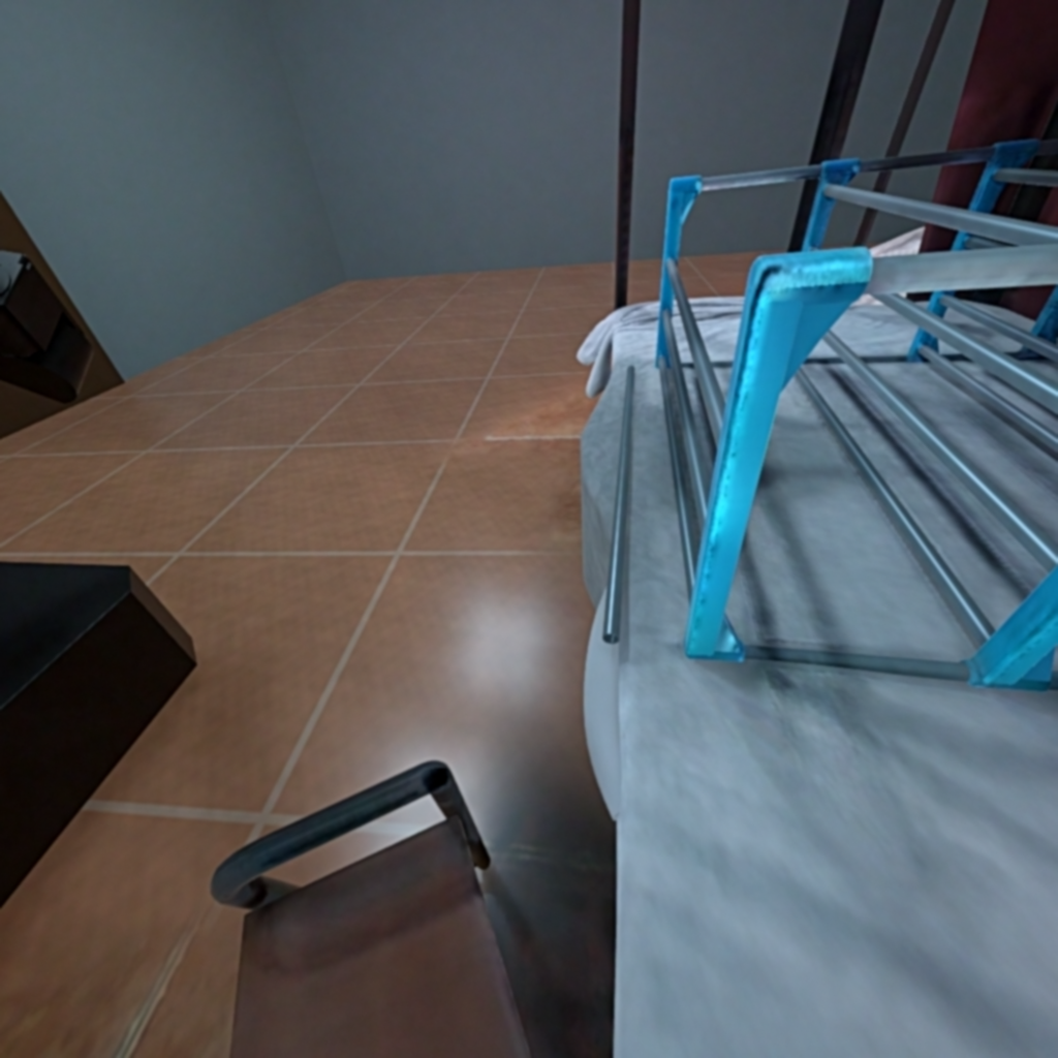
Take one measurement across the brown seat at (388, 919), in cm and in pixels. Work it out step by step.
Actual span ≈ 16.5 cm
Opposite edges: (242, 937), (486, 908)
Apparent span = √((486 - 242)² + (937 - 908)²) = 246 px
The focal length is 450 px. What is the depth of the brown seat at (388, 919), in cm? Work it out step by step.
Depth = focal length · actual span / apparent span = 450 · 16.5 / 246 = 30.2 cm
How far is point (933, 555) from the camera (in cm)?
35.2
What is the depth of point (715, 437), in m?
0.262
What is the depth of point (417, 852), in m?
0.332
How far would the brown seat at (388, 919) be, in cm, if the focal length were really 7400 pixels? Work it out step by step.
Depth = focal length · actual span / apparent span = 7400 · 16.5 / 246 = 496.3 cm
